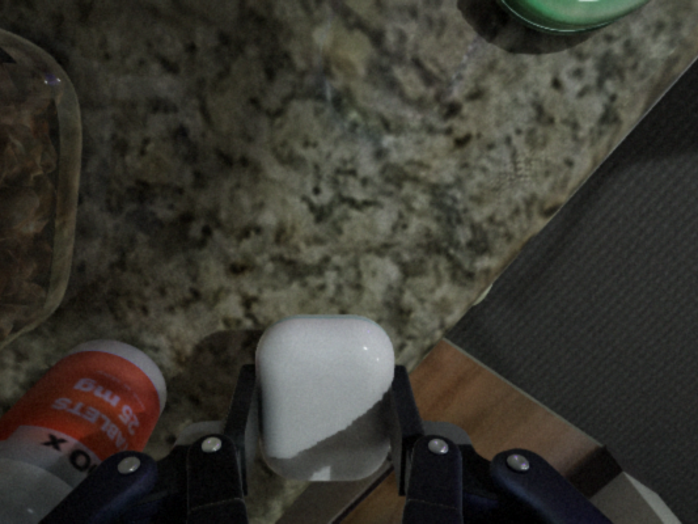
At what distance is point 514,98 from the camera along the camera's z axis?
0.18 meters

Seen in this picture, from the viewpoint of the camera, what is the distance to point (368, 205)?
0.619 ft

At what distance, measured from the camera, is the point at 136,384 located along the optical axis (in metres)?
0.19

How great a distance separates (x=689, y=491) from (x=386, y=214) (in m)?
1.87

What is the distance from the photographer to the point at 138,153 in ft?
0.58

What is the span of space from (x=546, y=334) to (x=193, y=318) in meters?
1.29

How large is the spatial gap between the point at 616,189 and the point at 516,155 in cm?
118.2

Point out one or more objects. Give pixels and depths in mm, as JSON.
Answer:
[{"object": "small white container", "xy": [320, 409], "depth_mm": 145}]

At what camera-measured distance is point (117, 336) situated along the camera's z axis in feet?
0.67

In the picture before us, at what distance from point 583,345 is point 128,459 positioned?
1.43 m

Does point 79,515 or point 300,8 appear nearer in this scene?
point 79,515

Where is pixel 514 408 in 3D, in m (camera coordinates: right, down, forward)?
(0.484, 0.430, 1.404)

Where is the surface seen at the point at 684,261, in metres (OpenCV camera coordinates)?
(0.874, -0.002, 1.271)

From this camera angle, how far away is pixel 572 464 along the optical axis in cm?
148.4

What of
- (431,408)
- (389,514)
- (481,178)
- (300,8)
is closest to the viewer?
(300,8)

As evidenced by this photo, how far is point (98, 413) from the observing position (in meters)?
0.16

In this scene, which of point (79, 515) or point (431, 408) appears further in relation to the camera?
point (431, 408)

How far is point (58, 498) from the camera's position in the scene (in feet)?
0.43
